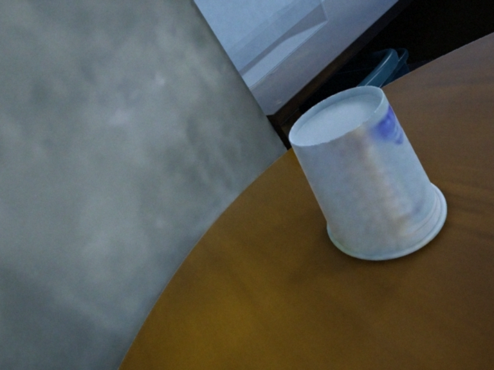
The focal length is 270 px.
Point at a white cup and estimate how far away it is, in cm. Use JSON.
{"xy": [371, 149], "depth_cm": 12.1}
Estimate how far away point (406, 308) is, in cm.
12.7
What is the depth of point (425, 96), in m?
0.239
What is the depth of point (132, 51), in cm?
22.9
